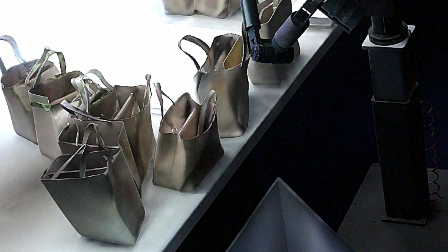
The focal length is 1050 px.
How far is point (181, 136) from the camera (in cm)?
352.0
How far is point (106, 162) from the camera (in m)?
3.42
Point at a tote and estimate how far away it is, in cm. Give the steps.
Location: (92, 202)
Edge pixels: (63, 154), (140, 230)
Span in the image = √((140 − 63)² + (230 − 154)²) = 108 px
Actual span ≈ 35.2 cm
Distance = focal length × actual span / span in the image = 1050 × 35.2 / 108 = 342.2 cm
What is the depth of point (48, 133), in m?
3.83
